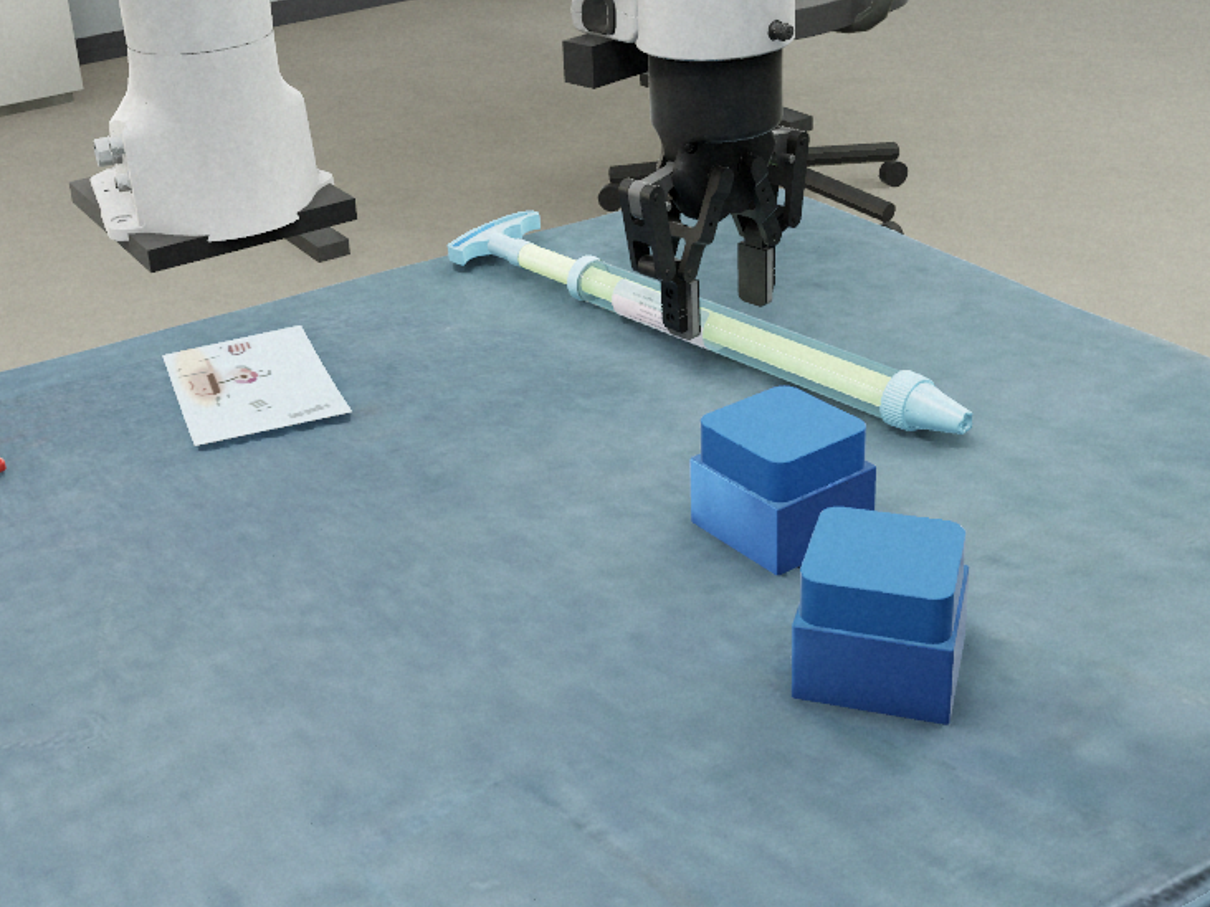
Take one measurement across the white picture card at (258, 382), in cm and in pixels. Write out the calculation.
Physical size ~ 9.2 cm
Endpoints: (178, 400), (325, 368)
Size in pixels = sqrt((325 - 178)**2 + (400 - 368)**2) = 150 px
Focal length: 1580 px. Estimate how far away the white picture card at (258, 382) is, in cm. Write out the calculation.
Depth = focal length * physical size / size in pixels = 1580 * 9.2 / 150 = 96.9 cm
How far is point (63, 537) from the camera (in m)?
0.82
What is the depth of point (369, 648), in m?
0.71
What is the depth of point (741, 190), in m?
0.92
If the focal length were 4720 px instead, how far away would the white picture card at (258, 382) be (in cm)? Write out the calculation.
Depth = focal length * physical size / size in pixels = 4720 * 9.2 / 150 = 289.5 cm
